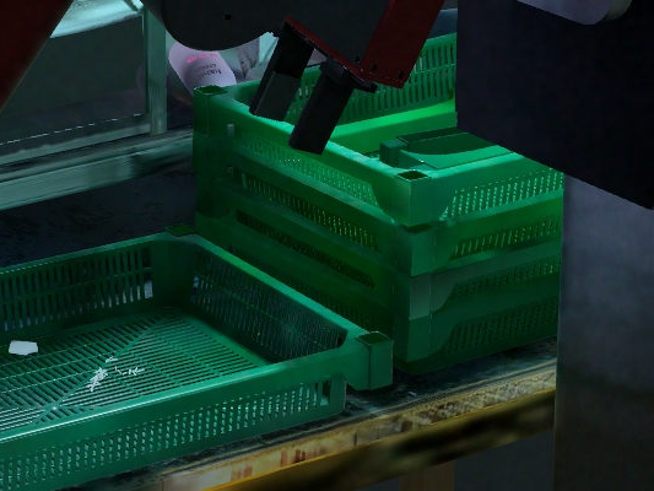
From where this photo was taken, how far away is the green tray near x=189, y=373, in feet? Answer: 7.3
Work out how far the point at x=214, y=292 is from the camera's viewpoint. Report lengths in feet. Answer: 7.6
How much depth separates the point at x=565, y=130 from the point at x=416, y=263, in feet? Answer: 1.6
